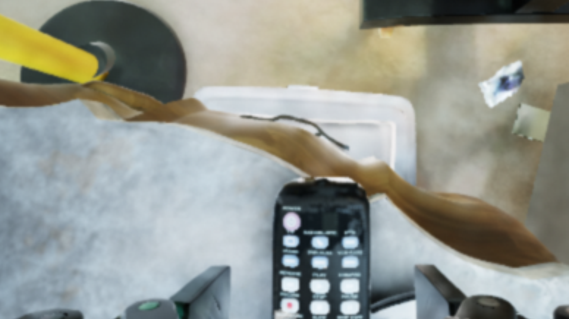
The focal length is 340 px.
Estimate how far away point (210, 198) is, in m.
0.190
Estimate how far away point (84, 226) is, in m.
0.188
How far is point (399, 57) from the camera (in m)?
0.776
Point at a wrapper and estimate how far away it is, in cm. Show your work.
Location: (512, 73)
Opposite edges: (484, 97), (522, 70)
Size in pixels = sqrt((522 - 484)**2 + (97 - 70)**2) = 47 px
True size ~ 10.4 cm
Depth = focal length * true size / size in pixels = 340 * 10.4 / 47 = 75.2 cm
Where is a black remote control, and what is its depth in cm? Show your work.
Location: (318, 300)
Opposite edges: (271, 275), (370, 275)
Size in pixels = 370 - 271 = 99 px
True size ~ 4.8 cm
Depth = focal length * true size / size in pixels = 340 * 4.8 / 99 = 16.5 cm
